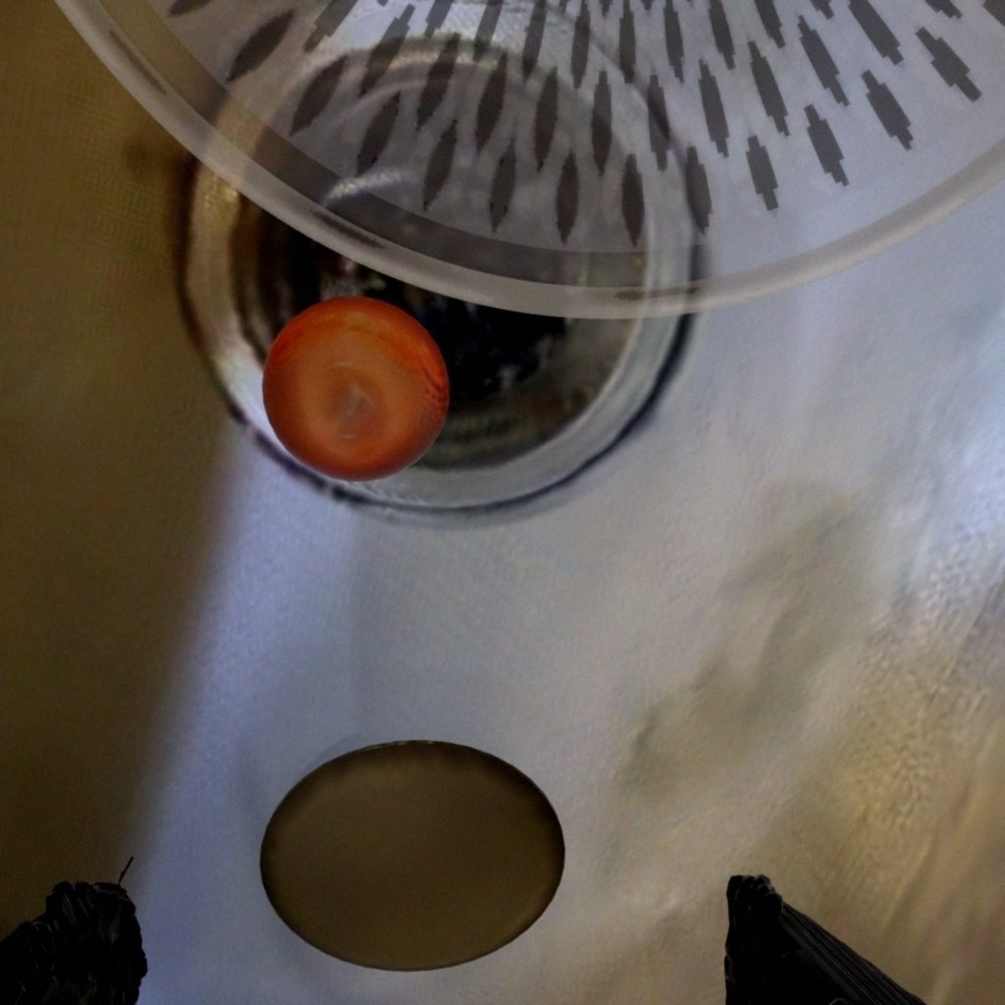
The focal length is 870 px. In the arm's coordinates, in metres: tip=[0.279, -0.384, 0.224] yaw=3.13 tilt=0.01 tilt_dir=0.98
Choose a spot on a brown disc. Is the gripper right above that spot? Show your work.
Brown disc: pixel (372, 885)
Where the gripper would land: (454, 508)
Offset right in the picture ≈ -0.019 m
Offset up in the picture ≈ -0.098 m
Picture right, in the arm's axes = (cos(yaw), sin(yaw)) = (cos(3.13), sin(3.13)) = (-1.000, 0.012)
Picture up, in the arm's axes = (-sin(yaw), cos(yaw)) = (-0.012, -1.000)
Move = offset right × picture right + offset up × picture up = -0.019 × (-1.000, 0.012) + (-0.098) × (-0.012, -1.000) = (0.020, 0.098) m
Target = tip + move = (0.279, -0.384) + (0.020, 0.098) = (0.299, -0.286) m
Distance to move = √(0.020² + 0.098²) = 0.100 m
Lined up (within 0.02 m)? 0.100 ≥ 0.02, so no
